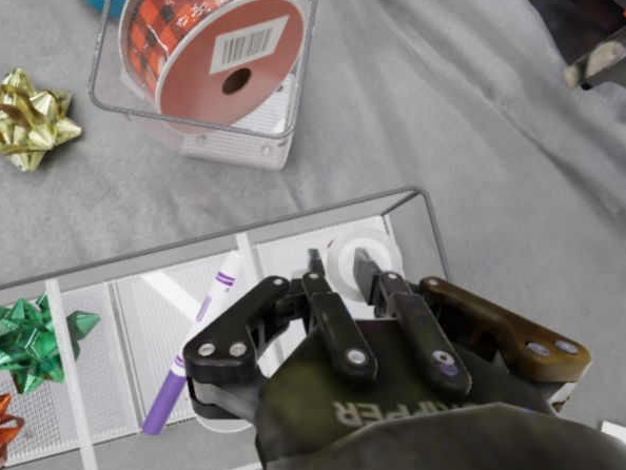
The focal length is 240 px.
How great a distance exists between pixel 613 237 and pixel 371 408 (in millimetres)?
276

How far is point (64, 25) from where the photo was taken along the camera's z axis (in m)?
0.19

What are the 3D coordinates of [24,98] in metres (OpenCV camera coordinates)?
(-0.210, -0.098, 0.166)

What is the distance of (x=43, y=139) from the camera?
0.525ft

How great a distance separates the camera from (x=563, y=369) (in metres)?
0.08

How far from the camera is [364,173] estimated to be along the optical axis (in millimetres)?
201

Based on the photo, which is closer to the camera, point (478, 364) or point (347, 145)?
point (478, 364)

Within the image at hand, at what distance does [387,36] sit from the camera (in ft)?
0.68

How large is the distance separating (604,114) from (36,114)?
434 millimetres

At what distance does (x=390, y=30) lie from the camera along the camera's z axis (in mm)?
212

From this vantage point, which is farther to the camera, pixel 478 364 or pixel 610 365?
pixel 610 365

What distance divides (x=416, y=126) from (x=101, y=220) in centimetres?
25.9

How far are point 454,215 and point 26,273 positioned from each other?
0.34 metres

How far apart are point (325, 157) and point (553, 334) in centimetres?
16.4

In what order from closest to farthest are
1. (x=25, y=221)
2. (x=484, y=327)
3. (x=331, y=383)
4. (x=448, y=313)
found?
1. (x=331, y=383)
2. (x=484, y=327)
3. (x=448, y=313)
4. (x=25, y=221)

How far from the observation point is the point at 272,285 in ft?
0.37

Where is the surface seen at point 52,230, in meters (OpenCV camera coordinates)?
(-0.203, -0.003, 0.173)

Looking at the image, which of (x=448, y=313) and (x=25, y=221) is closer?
(x=448, y=313)

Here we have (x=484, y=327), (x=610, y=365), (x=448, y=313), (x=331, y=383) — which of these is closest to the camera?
(x=331, y=383)

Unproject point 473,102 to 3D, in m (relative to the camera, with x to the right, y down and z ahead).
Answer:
(0.128, -0.106, 0.215)

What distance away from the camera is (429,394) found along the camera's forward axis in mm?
66

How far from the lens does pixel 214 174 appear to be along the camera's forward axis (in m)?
0.19

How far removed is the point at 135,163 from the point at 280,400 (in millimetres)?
203
